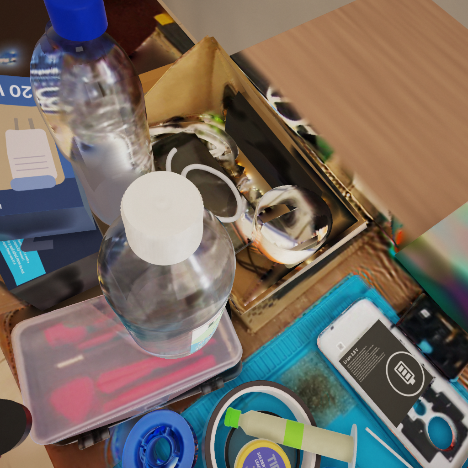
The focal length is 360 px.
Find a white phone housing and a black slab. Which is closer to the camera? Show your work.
White phone housing: pixel (371, 337), depth ≈ 33.9 cm
Black slab: pixel (255, 136), depth ≈ 39.2 cm
Depths: 33.9 < 39.2
Closer: white phone housing
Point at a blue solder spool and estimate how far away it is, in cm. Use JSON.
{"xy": [138, 449], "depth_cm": 26.5}
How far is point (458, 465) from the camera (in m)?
0.302
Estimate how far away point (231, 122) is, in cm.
40.9
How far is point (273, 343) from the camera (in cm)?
33.5
